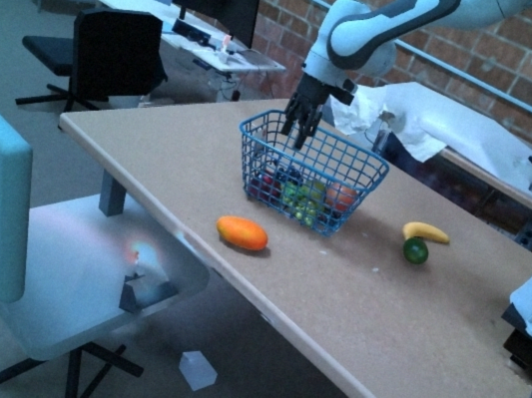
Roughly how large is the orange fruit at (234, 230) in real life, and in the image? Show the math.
True size ≈ 10.9 cm
Opposite edges: (216, 224), (267, 241)
Size in the image = √((267 - 216)² + (241 - 224)²) = 54 px
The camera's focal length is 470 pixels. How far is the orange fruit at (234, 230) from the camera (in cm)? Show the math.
Distance from the camera = focal length × true size / size in the image = 470 × 10.9 / 54 = 94.9 cm
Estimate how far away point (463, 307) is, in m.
1.07
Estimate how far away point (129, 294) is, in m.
1.14
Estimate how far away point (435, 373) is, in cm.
86.2
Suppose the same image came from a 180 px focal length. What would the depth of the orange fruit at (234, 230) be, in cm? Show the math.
Distance from the camera = focal length × true size / size in the image = 180 × 10.9 / 54 = 36.3 cm
